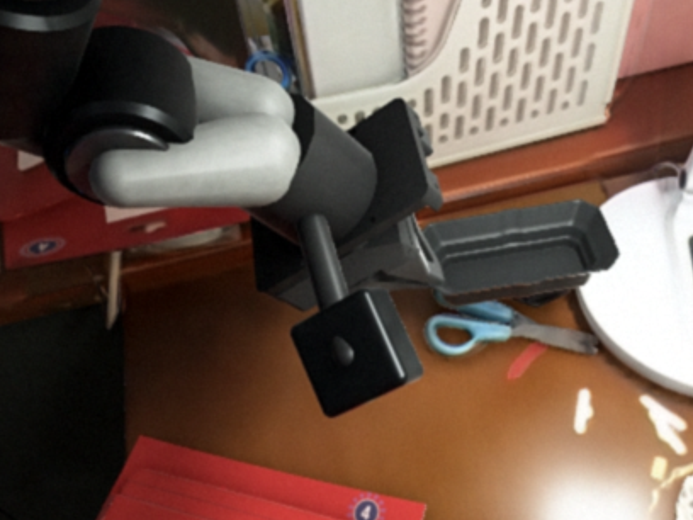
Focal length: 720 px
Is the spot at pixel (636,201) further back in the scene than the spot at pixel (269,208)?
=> yes
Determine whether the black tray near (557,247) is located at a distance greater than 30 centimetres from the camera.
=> yes
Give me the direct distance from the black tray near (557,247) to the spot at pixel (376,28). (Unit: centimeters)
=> 17.9 centimetres
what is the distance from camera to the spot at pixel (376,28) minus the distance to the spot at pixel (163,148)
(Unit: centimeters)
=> 18.6 centimetres
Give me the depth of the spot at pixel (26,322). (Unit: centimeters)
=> 56.2 centimetres
